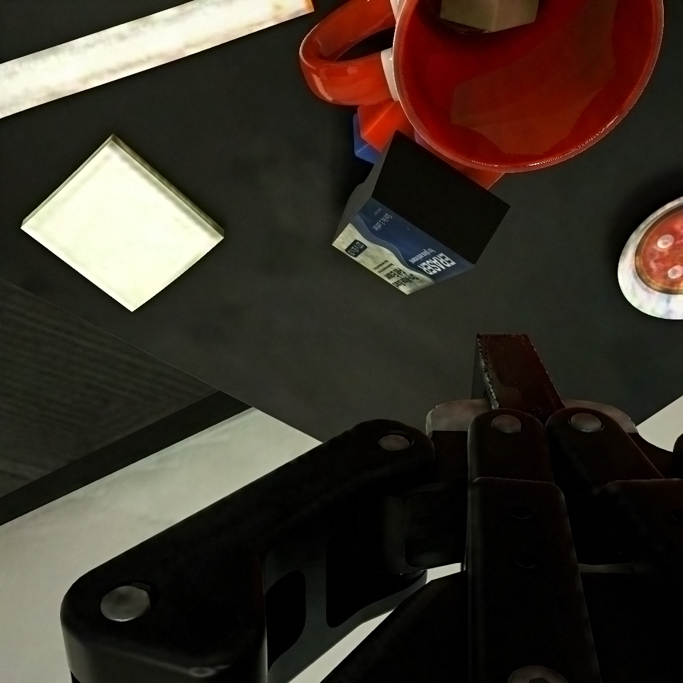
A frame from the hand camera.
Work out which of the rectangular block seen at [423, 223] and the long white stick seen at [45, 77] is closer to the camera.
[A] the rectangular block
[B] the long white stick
[A]
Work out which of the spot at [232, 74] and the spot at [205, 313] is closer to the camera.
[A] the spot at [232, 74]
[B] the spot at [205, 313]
[A]
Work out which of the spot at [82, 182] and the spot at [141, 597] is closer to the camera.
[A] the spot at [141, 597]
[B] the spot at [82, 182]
[A]
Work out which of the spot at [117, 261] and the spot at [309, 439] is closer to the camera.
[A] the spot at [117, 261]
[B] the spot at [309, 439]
[A]
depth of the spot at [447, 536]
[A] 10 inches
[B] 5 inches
[B]
